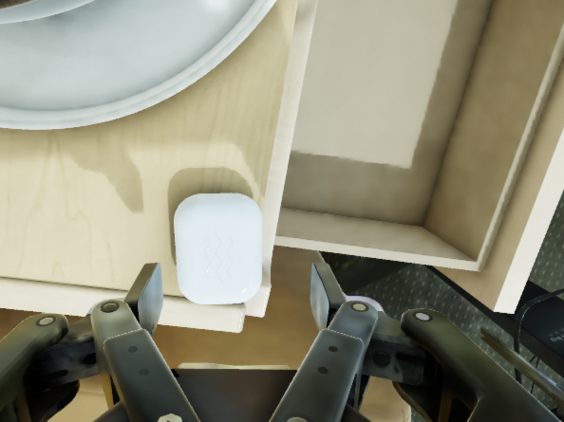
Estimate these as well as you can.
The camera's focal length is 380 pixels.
Robot, is the point at (388, 32) under 20 centimetres from your finger tips?
[A] Yes
[B] No
B
